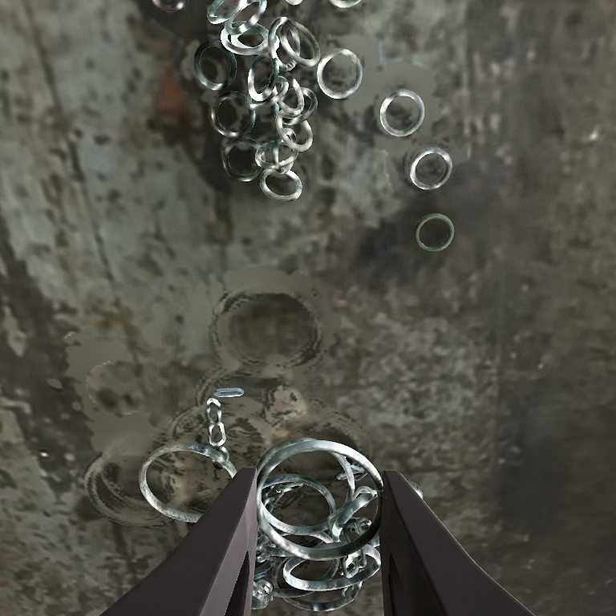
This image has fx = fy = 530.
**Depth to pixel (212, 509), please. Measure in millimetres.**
83 mm

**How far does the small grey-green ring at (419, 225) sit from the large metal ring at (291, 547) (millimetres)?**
70 mm

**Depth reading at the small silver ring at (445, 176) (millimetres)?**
105 mm

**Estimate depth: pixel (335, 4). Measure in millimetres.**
92 mm

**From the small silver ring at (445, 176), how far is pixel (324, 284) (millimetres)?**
34 mm

